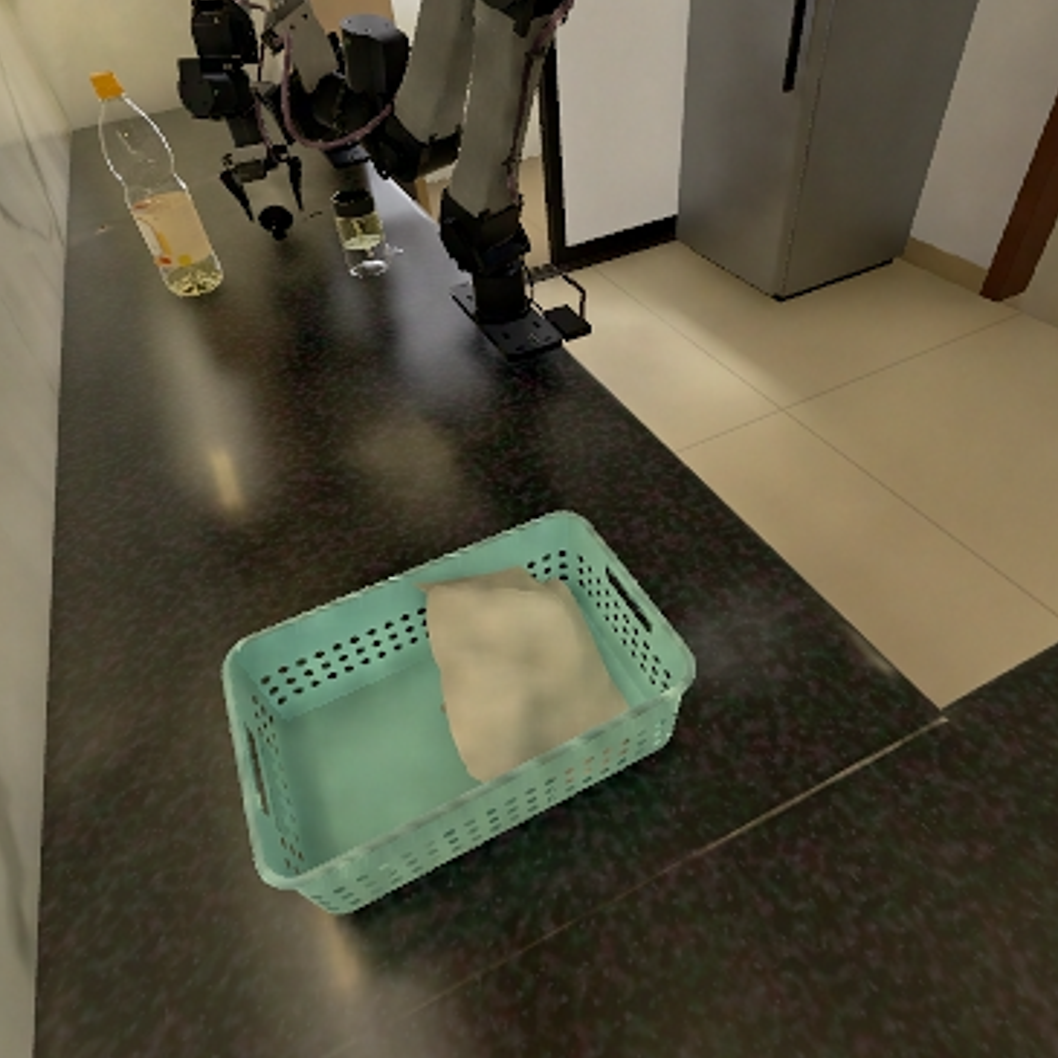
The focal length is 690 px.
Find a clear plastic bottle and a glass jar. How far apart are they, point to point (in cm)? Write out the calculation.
Clear plastic bottle: pixel (166, 224), depth ≈ 94.8 cm
Glass jar: pixel (357, 221), depth ≈ 97.0 cm
Gap across the image ≈ 25.7 cm
Depth gap = 97.0 − 94.8 = 2.2 cm
Distance = √(gap across the image² + depth gap²) = √(25.7² + 2.2²) = 25.8 cm
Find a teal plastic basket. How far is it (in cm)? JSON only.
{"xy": [381, 717], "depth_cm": 50.1}
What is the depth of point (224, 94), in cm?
100.9
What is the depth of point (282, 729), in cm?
49.2
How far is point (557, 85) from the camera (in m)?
2.383
